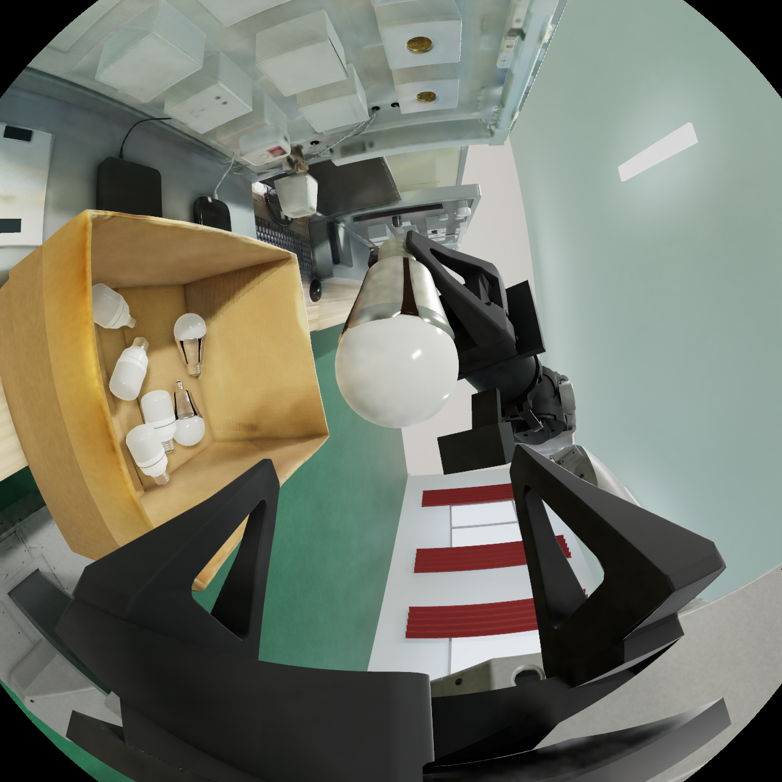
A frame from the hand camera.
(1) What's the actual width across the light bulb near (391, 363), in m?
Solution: Just about 0.055 metres.
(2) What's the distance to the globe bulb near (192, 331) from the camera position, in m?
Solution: The camera is 0.483 metres from the globe bulb near (192, 331).
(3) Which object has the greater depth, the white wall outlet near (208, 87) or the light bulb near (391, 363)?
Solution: The white wall outlet sits farther back.
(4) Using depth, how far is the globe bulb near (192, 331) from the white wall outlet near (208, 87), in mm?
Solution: Around 374 millimetres, point to point.
